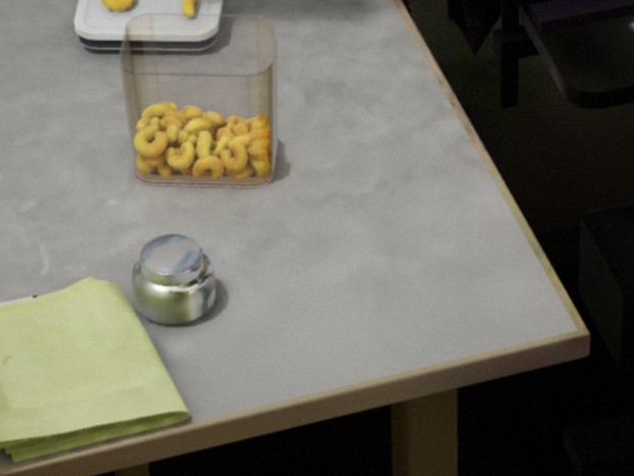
Operator: Along the viewing direction, how far away is the clear food container at (226, 92)?
Robot: The clear food container at (226, 92) lies at roughly 2.92m from the camera.
Operator: Depth check: is point (588, 269) in front of the silver round jar lid at (159, 261) from the camera's point of view? Answer yes or no.
Robot: No
Operator: From where this photo was taken, how far away is the yellow green cloth at (77, 338)?
Robot: The camera sees the yellow green cloth at (77, 338) at a depth of 2.80m.
Operator: Find the distance between point (200, 373) and the camera.
Robot: Point (200, 373) lies at roughly 2.79m from the camera.
